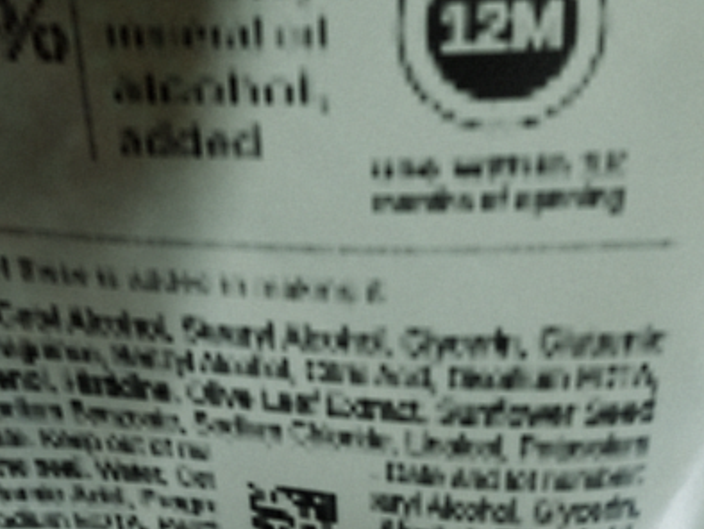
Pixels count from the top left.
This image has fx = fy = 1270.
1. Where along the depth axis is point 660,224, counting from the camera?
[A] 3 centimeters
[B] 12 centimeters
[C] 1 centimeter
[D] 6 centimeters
[D]
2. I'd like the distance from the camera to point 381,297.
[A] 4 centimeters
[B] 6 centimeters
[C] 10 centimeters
[B]
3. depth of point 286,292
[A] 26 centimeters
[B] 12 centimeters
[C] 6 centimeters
[C]
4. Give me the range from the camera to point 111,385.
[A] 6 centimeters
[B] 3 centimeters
[A]
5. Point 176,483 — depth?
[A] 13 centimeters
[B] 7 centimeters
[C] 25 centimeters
[B]
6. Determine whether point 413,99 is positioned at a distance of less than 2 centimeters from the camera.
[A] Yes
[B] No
[B]
